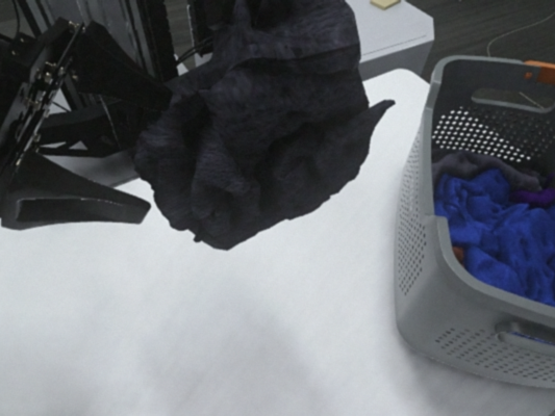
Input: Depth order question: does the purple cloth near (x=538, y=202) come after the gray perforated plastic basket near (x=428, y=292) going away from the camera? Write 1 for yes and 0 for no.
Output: 1
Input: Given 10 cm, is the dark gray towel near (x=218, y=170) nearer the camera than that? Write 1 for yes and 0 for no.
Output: 0
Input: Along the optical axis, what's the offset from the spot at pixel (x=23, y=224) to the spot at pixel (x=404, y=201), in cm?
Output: 32.9 cm more distance.
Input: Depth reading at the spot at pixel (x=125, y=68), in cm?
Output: Somewhere near 27.6 cm.
